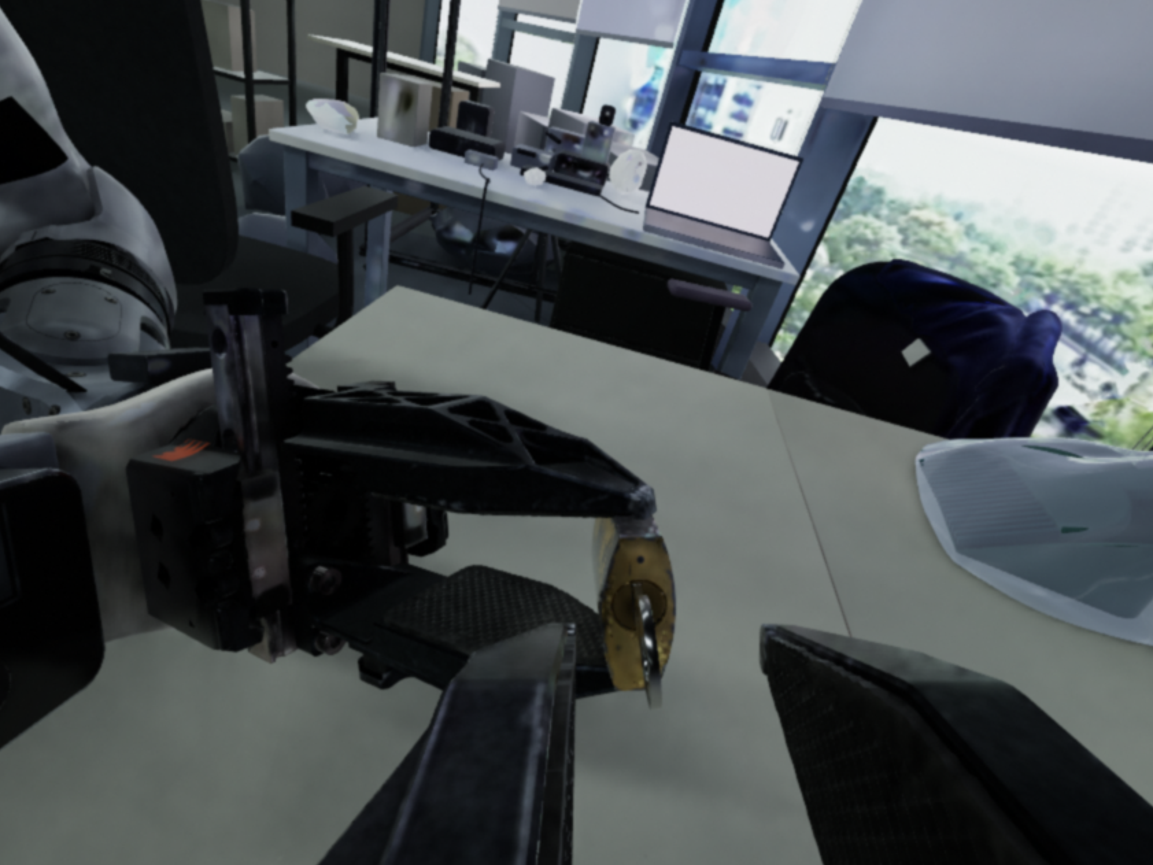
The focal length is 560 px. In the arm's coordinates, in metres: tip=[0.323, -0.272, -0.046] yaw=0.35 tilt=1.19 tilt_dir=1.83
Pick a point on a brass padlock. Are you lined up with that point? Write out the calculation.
Brass padlock: at (625, 565)
Spot straight below the gripper: (651, 676)
Gap right in the image ≈ -0.003 m
Gap up in the image ≈ 0.015 m
Image right, in the arm's axes = (cos(yaw), sin(yaw)) = (cos(0.35), sin(0.35)) = (0.939, 0.343)
Image up, in the arm's axes = (-sin(yaw), cos(yaw)) = (-0.343, 0.939)
Move = gap right × image right + gap up × image up = -0.003 × (0.939, 0.343) + 0.015 × (-0.343, 0.939) = (-0.008, 0.013) m
New position = tip + move = (0.323, -0.272) + (-0.008, 0.013) = (0.315, -0.259) m
Length of the move = √((-0.008)² + 0.013²) = 0.015 m
Lined up (within 0.02 m)? 0.015 < 0.02, so yes
